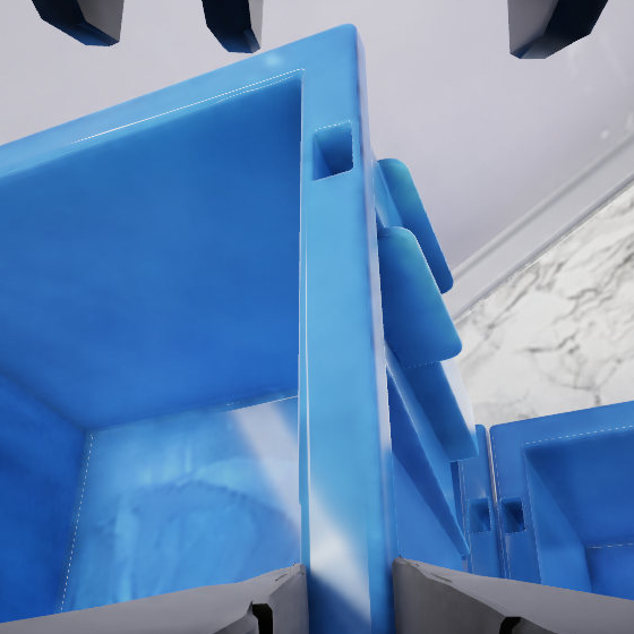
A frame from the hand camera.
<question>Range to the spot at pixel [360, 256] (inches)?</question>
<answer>Looks like 4.7in.</answer>
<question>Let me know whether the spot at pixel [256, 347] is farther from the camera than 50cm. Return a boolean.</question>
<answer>false</answer>
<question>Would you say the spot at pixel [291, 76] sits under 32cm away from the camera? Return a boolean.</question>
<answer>true</answer>
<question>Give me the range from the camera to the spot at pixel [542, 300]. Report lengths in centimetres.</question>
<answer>45.0cm or so.</answer>
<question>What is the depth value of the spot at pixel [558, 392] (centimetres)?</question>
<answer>Roughly 41.6cm from the viewpoint.</answer>
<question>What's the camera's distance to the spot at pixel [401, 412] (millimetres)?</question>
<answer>It's roughly 139mm from the lens.</answer>
